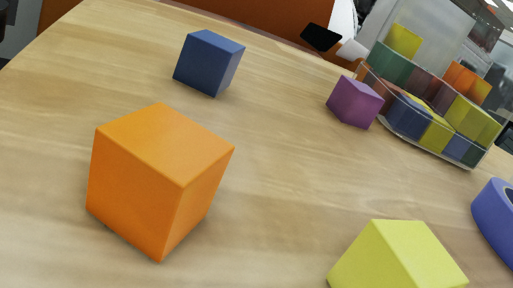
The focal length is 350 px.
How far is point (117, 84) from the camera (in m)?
0.140
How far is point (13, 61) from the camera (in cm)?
11.8
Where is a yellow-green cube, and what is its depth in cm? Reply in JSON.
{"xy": [375, 286], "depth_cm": 8.5}
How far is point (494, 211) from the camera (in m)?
0.184
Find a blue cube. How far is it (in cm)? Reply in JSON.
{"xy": [211, 67], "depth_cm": 16.2}
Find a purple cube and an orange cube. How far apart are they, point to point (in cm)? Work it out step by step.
Purple cube: at (364, 108), depth ≈ 22.5 cm
Orange cube: at (151, 200), depth ≈ 7.1 cm
Gap in the image plane ≈ 9.8 cm
Depth gap = 22.5 − 7.1 = 15.4 cm
Total distance = √(gap in the image plane² + depth gap²) = √(9.8² + 15.4²) = 18.3 cm
